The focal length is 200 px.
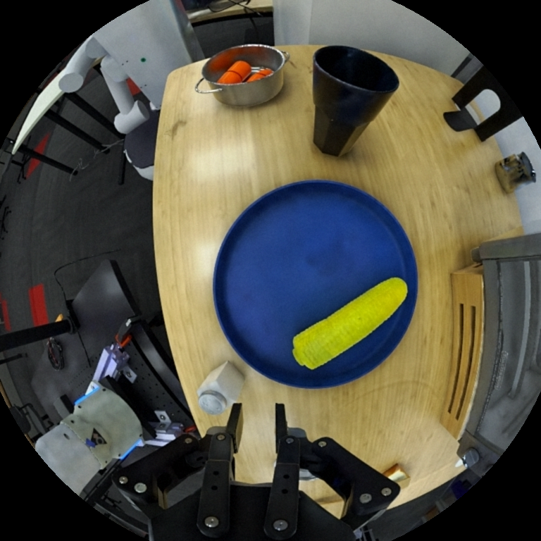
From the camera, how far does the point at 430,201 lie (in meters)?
0.22

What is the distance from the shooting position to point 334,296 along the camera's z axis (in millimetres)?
229

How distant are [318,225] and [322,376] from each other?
18.6cm

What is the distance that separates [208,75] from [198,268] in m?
0.30

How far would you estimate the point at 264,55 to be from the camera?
0.641 ft

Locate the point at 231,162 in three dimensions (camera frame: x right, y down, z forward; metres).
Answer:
(-0.051, -0.141, 0.238)

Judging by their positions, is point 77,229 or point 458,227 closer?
point 458,227

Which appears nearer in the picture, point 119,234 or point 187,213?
point 187,213

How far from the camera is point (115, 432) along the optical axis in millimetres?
215

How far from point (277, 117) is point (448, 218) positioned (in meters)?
0.29

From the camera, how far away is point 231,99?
0.21m

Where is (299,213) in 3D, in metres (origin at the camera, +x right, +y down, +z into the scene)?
(0.033, -0.067, 0.230)

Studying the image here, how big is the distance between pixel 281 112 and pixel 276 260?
217 mm

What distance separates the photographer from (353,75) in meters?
0.13

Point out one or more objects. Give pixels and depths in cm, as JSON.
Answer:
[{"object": "white shaker", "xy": [227, 375], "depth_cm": 21.3}, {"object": "dark cup", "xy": [340, 123], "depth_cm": 15.6}, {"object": "yellow corn cob", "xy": [368, 311], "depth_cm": 18.8}, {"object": "silver pot", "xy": [263, 94], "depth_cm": 21.0}, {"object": "black bookend", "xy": [452, 127], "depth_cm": 20.7}]

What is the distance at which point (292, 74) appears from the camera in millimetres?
229

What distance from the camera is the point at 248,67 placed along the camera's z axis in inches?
8.18

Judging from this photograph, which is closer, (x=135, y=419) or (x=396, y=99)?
(x=396, y=99)
